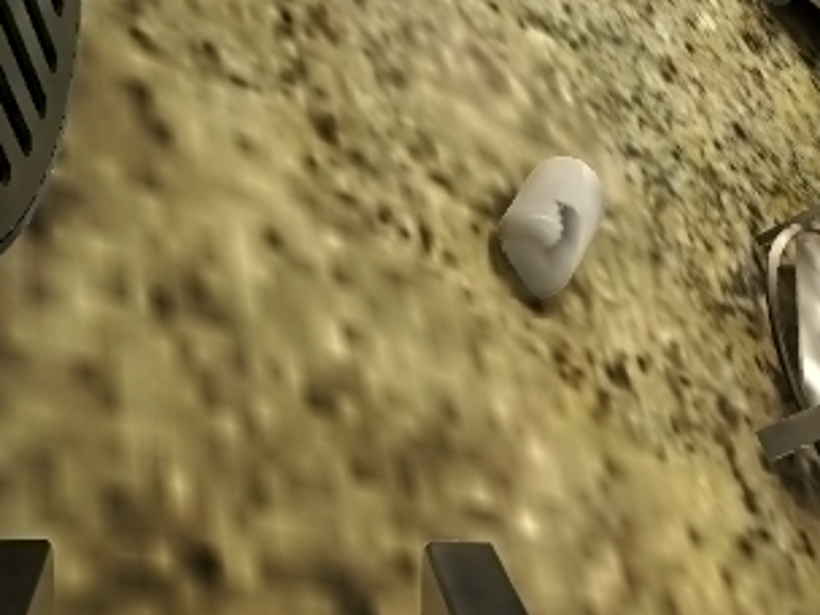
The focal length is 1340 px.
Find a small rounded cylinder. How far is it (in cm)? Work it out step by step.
Location: (538, 211)
Edge pixels: (512, 202), (587, 245)
Size in pixels = √((587 - 512)² + (245 - 202)²) = 86 px
True size ≈ 2.0 cm
Distance = focal length · true size / size in pixels = 1340 · 2.0 / 86 = 31.2 cm
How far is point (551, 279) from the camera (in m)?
0.291
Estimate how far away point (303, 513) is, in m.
0.220
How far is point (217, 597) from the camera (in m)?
0.200
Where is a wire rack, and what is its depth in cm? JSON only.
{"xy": [813, 311], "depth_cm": 35.6}
